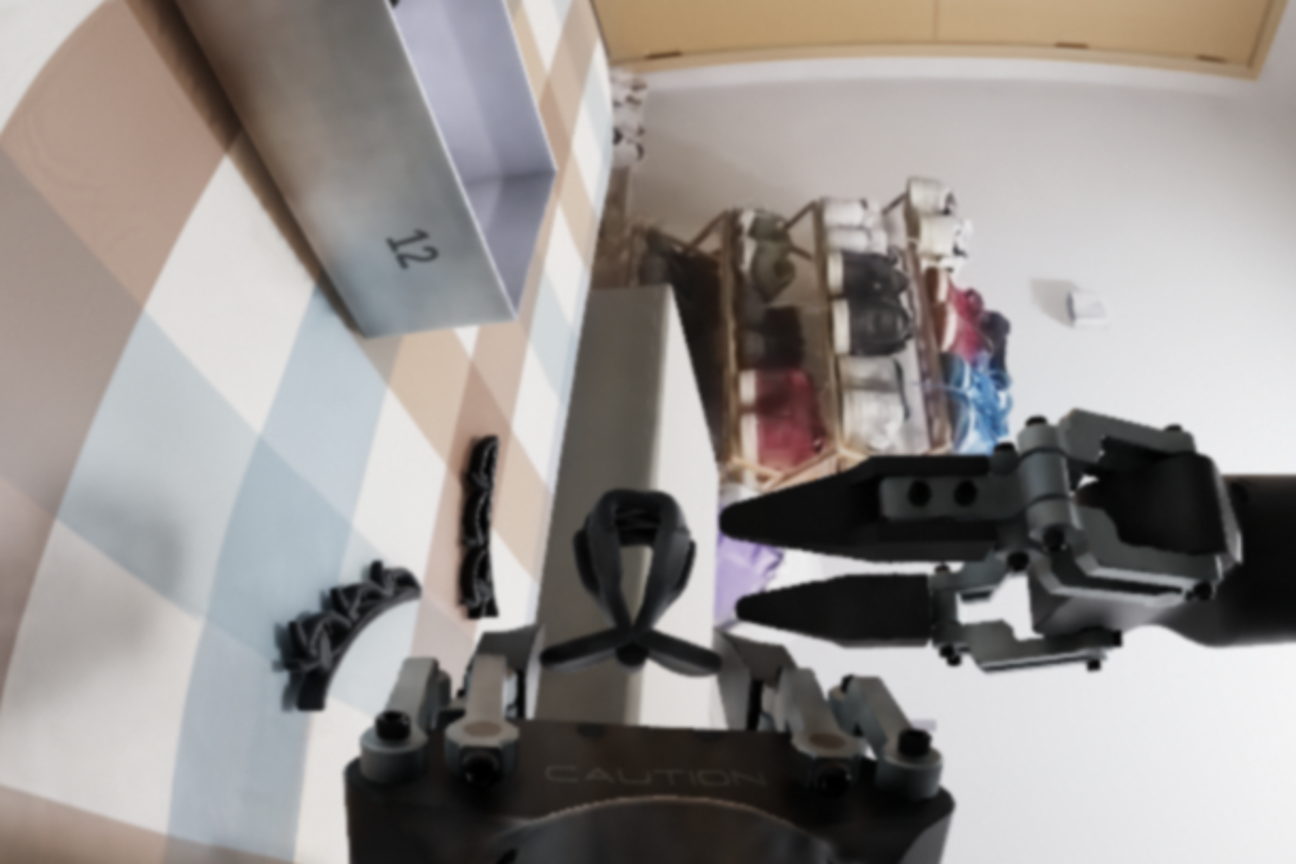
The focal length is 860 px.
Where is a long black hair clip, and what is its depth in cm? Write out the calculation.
Position in the image: (484, 458)
Edge pixels: (479, 441), (479, 619)
Size in the image = 619 - 441 = 178 px
Real size ≈ 8.9 cm
Distance from the camera = focal length · real size / size in the image = 860 · 8.9 / 178 = 43.0 cm
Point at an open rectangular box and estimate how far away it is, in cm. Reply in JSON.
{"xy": [428, 184], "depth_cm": 25.3}
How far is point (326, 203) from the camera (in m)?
0.261
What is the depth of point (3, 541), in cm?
15.6
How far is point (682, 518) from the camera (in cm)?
21.4
